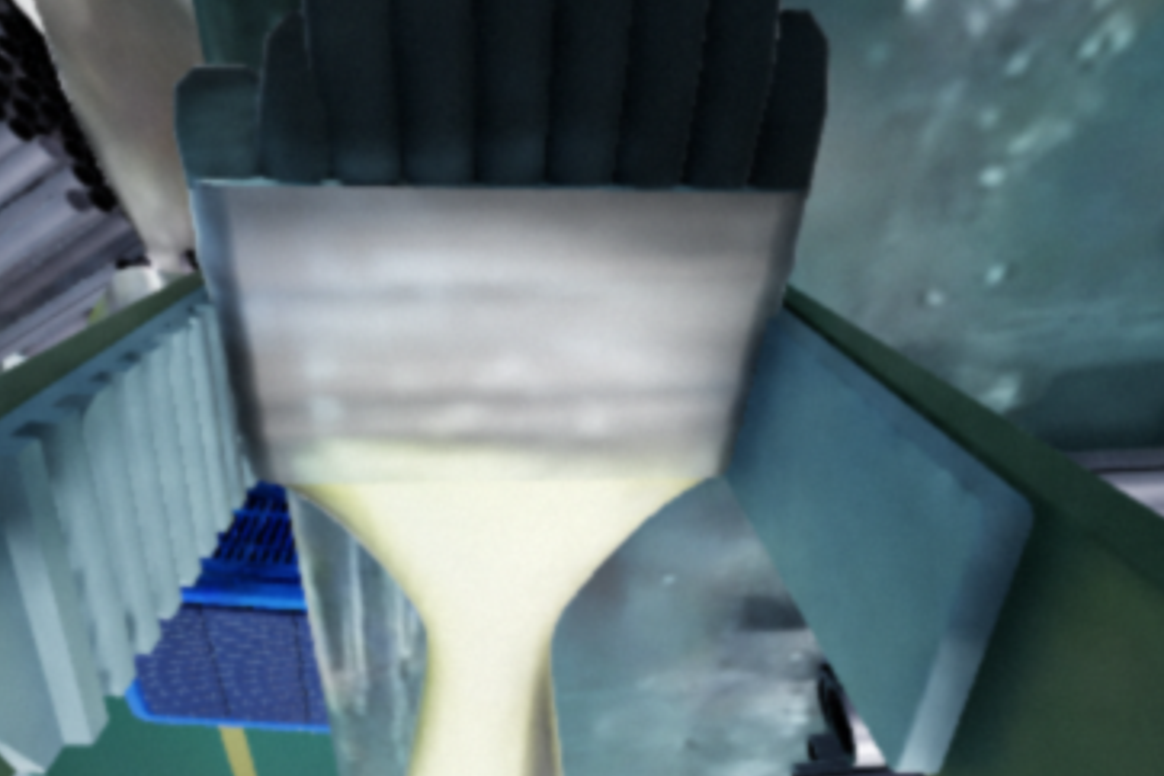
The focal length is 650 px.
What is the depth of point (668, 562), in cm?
18.1
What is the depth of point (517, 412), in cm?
7.2
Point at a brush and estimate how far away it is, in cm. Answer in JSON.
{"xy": [428, 216], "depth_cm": 6.0}
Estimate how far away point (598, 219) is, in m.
0.061
